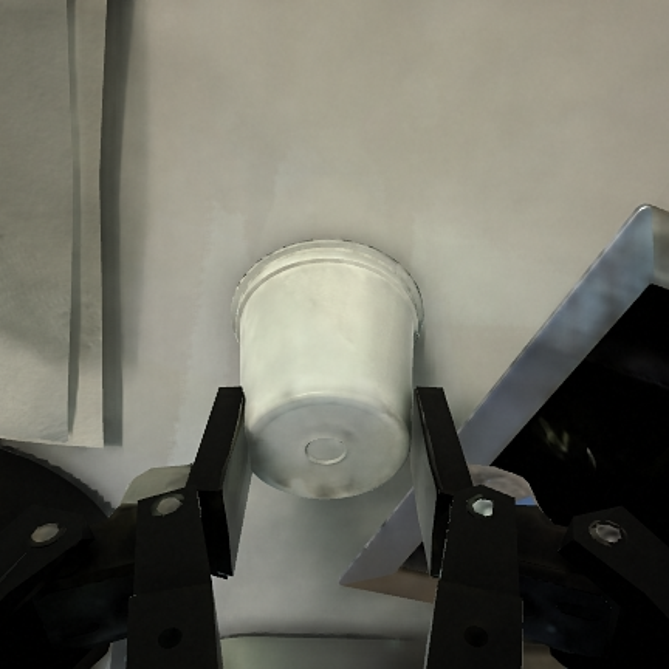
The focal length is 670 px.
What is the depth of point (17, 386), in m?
0.181
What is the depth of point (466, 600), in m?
0.089
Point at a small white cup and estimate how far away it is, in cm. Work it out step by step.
Location: (350, 312)
Opposite edges: (327, 240), (327, 498)
Apparent size = 498 − 240 = 258 px
True size ≈ 6.1 cm
Distance from the camera = focal length × true size / apparent size = 670 × 6.1 / 258 = 15.8 cm
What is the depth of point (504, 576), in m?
0.098
